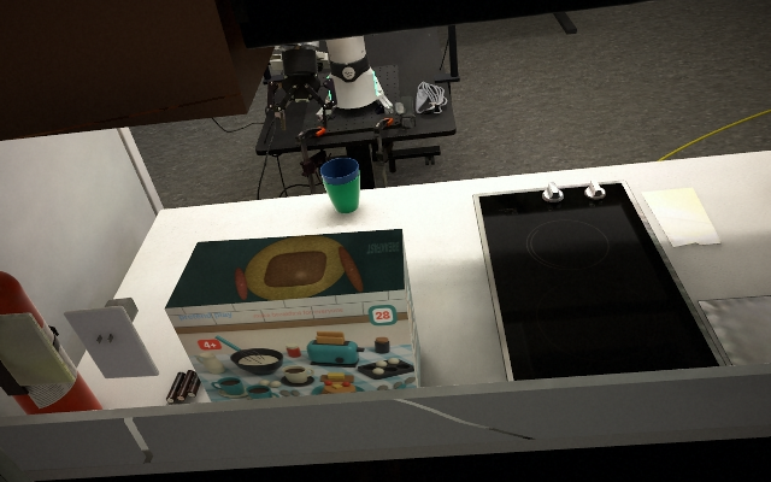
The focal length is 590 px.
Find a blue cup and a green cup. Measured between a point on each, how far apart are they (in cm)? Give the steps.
Blue cup: at (345, 174), depth ≈ 124.0 cm
Green cup: at (340, 193), depth ≈ 118.6 cm
Gap in the image plane ≈ 4.5 cm
Depth gap = 124.0 − 118.6 = 5.4 cm
Straight-line distance = √(gap in the image plane² + depth gap²) = √(4.5² + 5.4²) = 7.0 cm
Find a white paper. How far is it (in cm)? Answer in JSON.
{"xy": [690, 219], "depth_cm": 108.1}
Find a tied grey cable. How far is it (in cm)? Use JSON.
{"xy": [423, 97], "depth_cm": 191.8}
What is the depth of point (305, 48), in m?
1.26
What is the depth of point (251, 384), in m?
0.80
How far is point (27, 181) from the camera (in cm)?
100.0
